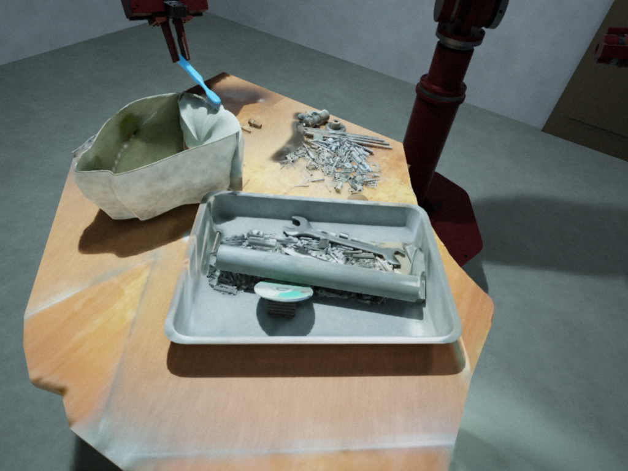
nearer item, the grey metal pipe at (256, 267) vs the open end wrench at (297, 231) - The grey metal pipe.
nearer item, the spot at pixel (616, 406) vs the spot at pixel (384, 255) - The spot at pixel (384, 255).
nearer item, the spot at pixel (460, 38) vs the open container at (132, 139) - The open container at (132, 139).
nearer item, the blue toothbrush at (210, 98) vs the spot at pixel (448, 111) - The blue toothbrush at (210, 98).
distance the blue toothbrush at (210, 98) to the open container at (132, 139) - 183 millimetres.
